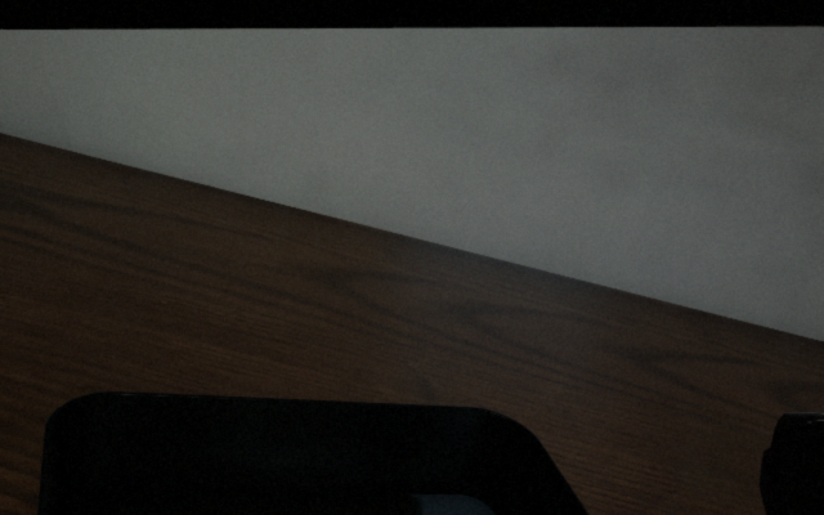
**How far sideways must you move the gripper to be aligned with the surface at (174, 469), in millimetres?**
left 84

**How far sideways must you move the gripper to be aligned with the surface at (175, 389), in millimetres?**
left 103

**How far sideways must you move the gripper to be aligned with the surface at (3, 277), in millimetres?**
left 203

**Forward distance along the gripper's axis, fingertips to the surface at (3, 277), in millimetres?**
344

